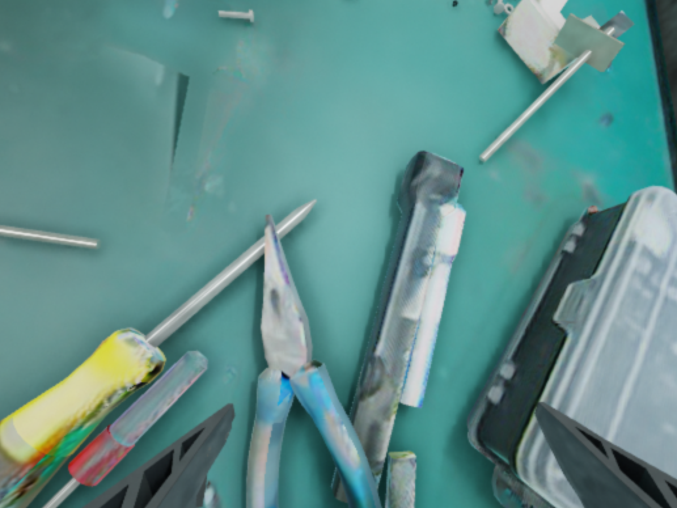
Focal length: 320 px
more distant of the white block near 542,22 / the blue handled needle nose pliers near 360,491:
The white block.
distance from the surface at 451,178 to the white block near 542,22:
12.8 cm.
the surface at 562,373–the blue handled needle nose pliers near 360,491 distance:
9.1 cm.
